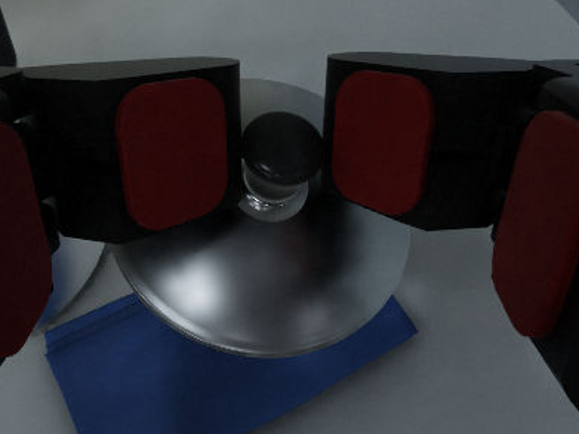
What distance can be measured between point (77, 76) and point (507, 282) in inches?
3.80

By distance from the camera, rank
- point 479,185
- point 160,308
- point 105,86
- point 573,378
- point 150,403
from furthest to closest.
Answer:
point 150,403 > point 160,308 > point 479,185 > point 105,86 > point 573,378

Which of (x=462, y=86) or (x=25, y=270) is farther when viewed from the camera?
(x=462, y=86)

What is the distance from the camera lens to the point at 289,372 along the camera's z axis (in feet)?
0.792

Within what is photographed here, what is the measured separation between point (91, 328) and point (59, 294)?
0.024 metres

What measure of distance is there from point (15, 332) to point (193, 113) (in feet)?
0.210

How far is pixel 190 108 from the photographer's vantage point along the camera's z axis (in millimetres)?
114

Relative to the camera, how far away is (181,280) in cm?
14.6

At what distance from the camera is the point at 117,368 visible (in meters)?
0.235

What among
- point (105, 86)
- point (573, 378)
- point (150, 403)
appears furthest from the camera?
point (150, 403)

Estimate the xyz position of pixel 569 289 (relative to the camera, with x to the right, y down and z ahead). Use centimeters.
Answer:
(4.0, 1.1, 7.3)

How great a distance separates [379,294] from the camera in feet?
0.532

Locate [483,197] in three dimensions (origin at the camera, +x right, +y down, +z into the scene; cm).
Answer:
(4.8, -0.4, 12.5)

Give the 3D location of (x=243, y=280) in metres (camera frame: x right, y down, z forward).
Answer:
(-0.014, 0.020, 0.147)

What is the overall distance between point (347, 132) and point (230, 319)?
2.53 inches

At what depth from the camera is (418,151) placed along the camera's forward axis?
11.8 centimetres

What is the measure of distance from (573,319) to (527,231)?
0.017 meters

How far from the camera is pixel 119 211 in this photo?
0.110m

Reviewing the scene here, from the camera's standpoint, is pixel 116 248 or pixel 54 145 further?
pixel 116 248

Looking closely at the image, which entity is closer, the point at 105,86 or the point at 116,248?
the point at 105,86

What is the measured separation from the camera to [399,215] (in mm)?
130

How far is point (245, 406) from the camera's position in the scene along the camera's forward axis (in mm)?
232

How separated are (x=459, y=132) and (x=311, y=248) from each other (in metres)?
0.058
